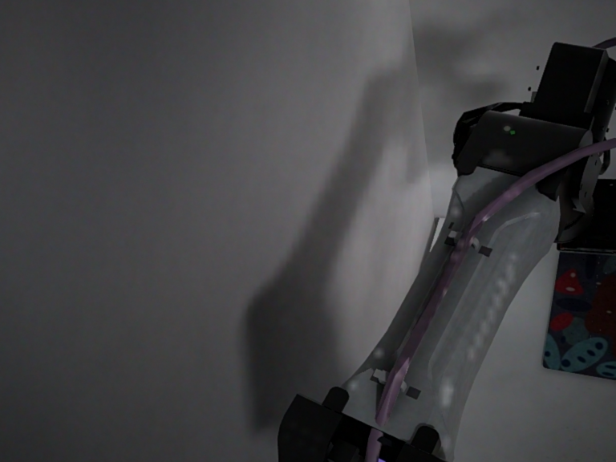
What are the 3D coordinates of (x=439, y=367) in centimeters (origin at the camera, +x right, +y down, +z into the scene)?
(6.9, 7.2, 37.6)

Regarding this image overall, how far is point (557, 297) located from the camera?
0.946 meters

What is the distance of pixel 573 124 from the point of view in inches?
19.60

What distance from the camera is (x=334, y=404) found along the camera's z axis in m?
0.375

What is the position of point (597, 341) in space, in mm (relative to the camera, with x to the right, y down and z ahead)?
(361, 137, 893)

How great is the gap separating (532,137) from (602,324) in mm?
541

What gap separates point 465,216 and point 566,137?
8.4cm

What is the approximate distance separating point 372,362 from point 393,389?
0.089 ft

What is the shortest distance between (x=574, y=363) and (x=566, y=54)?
1.610 feet

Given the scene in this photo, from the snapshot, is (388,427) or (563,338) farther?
(563,338)

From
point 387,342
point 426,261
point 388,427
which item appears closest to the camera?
point 388,427

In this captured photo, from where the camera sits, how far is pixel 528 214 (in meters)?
0.419

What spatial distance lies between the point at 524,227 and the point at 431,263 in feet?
0.190

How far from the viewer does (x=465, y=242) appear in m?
0.402

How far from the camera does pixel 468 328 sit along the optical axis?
1.269ft

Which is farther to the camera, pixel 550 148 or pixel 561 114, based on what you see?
pixel 561 114

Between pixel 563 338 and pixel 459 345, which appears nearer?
pixel 459 345

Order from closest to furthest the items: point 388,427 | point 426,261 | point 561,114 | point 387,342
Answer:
point 388,427 < point 387,342 < point 426,261 < point 561,114

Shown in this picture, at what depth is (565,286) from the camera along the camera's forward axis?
95.5 cm

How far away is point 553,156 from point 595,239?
7.38 inches

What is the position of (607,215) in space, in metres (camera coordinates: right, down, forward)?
(0.249, -0.013, 0.597)

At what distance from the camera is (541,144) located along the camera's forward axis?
0.446 m

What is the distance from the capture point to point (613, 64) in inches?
20.36
